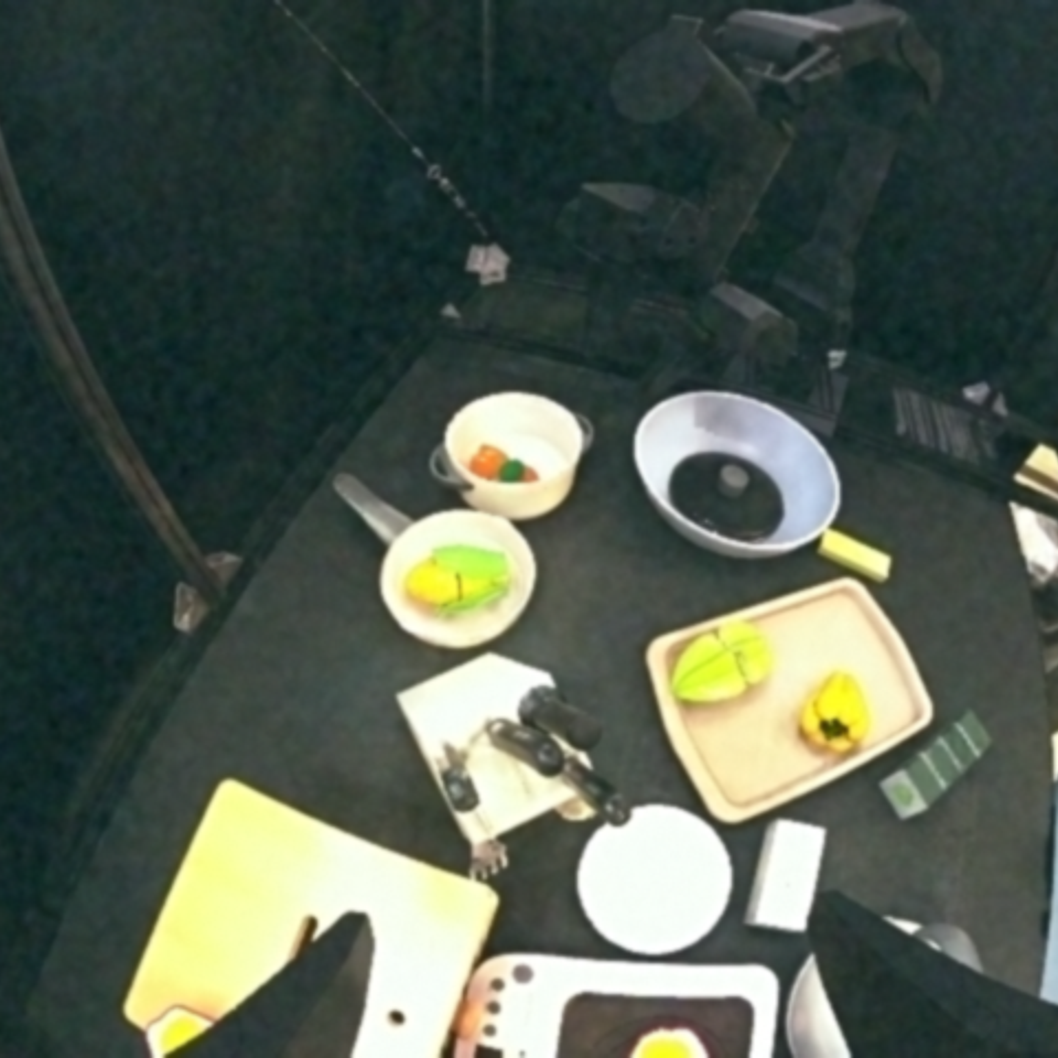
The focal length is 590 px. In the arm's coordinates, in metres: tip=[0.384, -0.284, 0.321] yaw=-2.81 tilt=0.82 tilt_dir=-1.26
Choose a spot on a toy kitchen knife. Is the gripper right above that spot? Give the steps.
Toy kitchen knife: at (552, 754)
Where the gripper would land: (540, 925)
Offset right in the picture ≈ -0.002 m
Offset up in the picture ≈ 0.066 m
Picture right, in the arm's axes = (cos(yaw), sin(yaw)) = (cos(-2.81), sin(-2.81)) = (-0.946, -0.326)
Picture up, in the arm's axes = (-sin(yaw), cos(yaw)) = (0.326, -0.946)
Move = offset right × picture right + offset up × picture up = -0.002 × (-0.946, -0.326) + 0.066 × (0.326, -0.946) = (0.023, -0.062) m
Target = tip + move = (0.384, -0.284) + (0.023, -0.062) = (0.407, -0.346) m
Distance to move = √(0.023² + (-0.062)²) = 0.066 m
Lined up (within 0.02 m)? 0.066 ≥ 0.02, so no
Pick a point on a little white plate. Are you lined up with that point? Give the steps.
Little white plate: at (620, 871)
Where the gripper would land: (540, 925)
Offset right in the picture ≈ 0.052 m
Offset up in the picture ≈ 0.034 m
Picture right, in the arm's axes = (cos(yaw), sin(yaw)) = (cos(-2.81), sin(-2.81)) = (-0.946, -0.326)
Picture up, in the arm's axes = (-sin(yaw), cos(yaw)) = (0.326, -0.946)
Move = offset right × picture right + offset up × picture up = 0.052 × (-0.946, -0.326) + 0.034 × (0.326, -0.946) = (-0.038, -0.049) m
Target = tip + move = (0.384, -0.284) + (-0.038, -0.049) = (0.346, -0.333) m
Distance to move = √((-0.038)² + (-0.049)²) = 0.062 m
Lined up (within 0.02 m)? 0.062 ≥ 0.02, so no
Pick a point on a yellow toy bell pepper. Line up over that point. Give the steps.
Yellow toy bell pepper: at (845, 708)
Where the gripper would land: (540, 925)
Offset right in the picture ≈ 0.209 m
Offset up in the picture ≈ 0.123 m
Picture right, in the arm's axes = (cos(yaw), sin(yaw)) = (cos(-2.81), sin(-2.81)) = (-0.946, -0.326)
Picture up, in the arm's axes = (-sin(yaw), cos(yaw)) = (0.326, -0.946)
Move = offset right × picture right + offset up × picture up = 0.209 × (-0.946, -0.326) + 0.123 × (0.326, -0.946) = (-0.158, -0.184) m
Target = tip + move = (0.384, -0.284) + (-0.158, -0.184) = (0.226, -0.468) m
Distance to move = √((-0.158)² + (-0.184)²) = 0.243 m
Lined up before the move (within 0.02 m)? 0.243 ≥ 0.02, so no
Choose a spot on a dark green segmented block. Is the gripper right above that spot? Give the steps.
Dark green segmented block: at (909, 776)
Where the gripper would land: (540, 925)
Offset right in the picture ≈ 0.259 m
Offset up in the picture ≈ 0.067 m
Picture right, in the arm's axes = (cos(yaw), sin(yaw)) = (cos(-2.81), sin(-2.81)) = (-0.946, -0.326)
Picture up, in the arm's axes = (-sin(yaw), cos(yaw)) = (0.326, -0.946)
Move = offset right × picture right + offset up × picture up = 0.259 × (-0.946, -0.326) + 0.067 × (0.326, -0.946) = (-0.223, -0.148) m
Target = tip + move = (0.384, -0.284) + (-0.223, -0.148) = (0.161, -0.432) m
Distance to move = √((-0.223)² + (-0.148)²) = 0.268 m
Lined up (within 0.02 m)? 0.268 ≥ 0.02, so no
